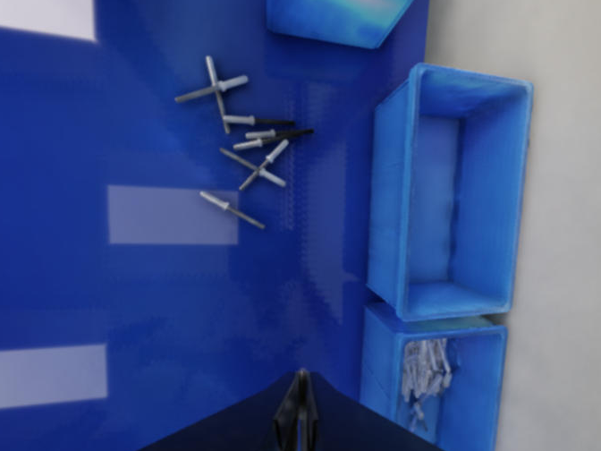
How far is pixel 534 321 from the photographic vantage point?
132mm

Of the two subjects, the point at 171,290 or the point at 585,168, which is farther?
the point at 171,290

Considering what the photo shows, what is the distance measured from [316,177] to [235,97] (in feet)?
0.25

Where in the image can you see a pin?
[222, 85]

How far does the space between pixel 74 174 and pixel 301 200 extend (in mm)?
143

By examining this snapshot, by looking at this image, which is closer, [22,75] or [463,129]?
[22,75]

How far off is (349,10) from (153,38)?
122 mm

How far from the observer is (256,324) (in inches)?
6.83

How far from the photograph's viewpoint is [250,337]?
17.4 centimetres

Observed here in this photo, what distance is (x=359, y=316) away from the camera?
0.18 meters

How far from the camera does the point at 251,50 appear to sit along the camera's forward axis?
15.7cm

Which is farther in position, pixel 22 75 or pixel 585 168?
pixel 22 75

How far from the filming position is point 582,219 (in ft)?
0.37

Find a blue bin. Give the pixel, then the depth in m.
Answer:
[471, 165], 0.170 m

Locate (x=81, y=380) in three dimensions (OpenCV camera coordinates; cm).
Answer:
(-14.5, 10.4, 16.0)

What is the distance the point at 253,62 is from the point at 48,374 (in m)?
0.25

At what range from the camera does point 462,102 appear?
0.15 meters

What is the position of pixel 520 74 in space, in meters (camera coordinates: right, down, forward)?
(0.144, -0.098, 0.143)

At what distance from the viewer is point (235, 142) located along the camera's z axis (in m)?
0.16

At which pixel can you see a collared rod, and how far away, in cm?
(285, 123), 16.0 cm
